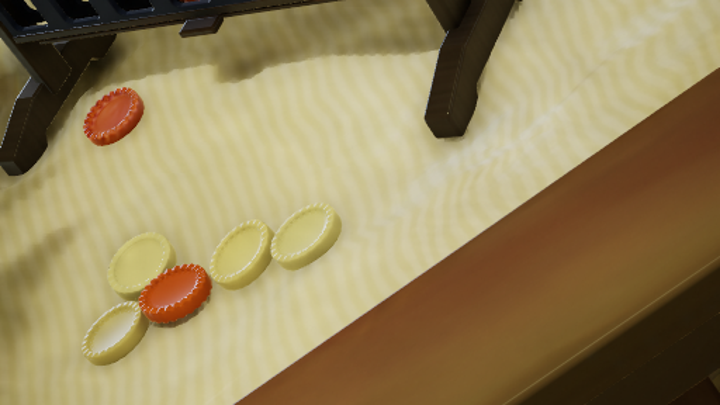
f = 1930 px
How far does the spot at pixel <709, 117> lie from the point of view of this shot?
58.4 cm
How far does the spot at pixel <639, 343> lie from the point of view of this shot?
55.5 cm
How far does the red chip @ <97, 127> lie from the point of view of this shot?
92.8 cm
How far does the spot at pixel <668, 395> lie from the point of view of this shot?
61.1 cm
